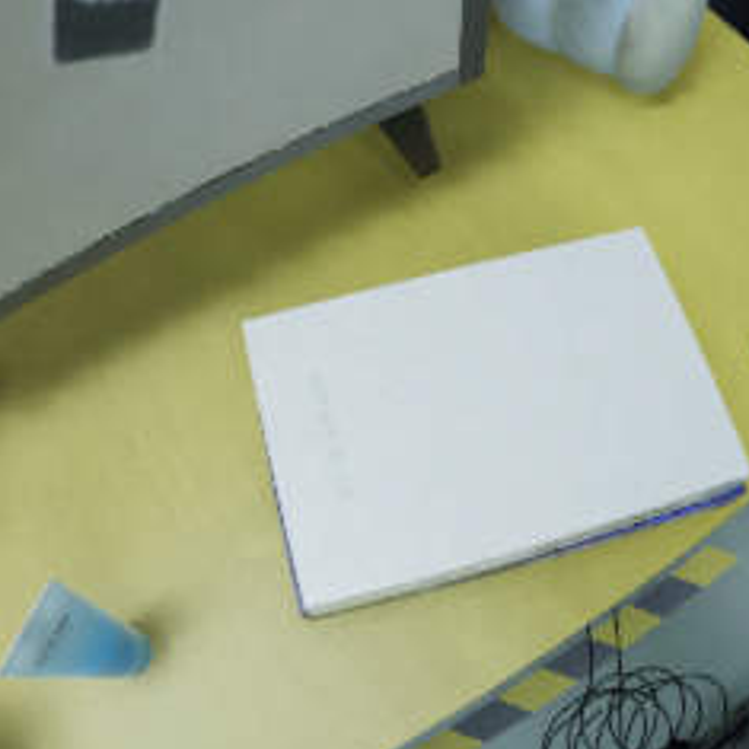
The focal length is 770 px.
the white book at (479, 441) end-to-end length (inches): 10
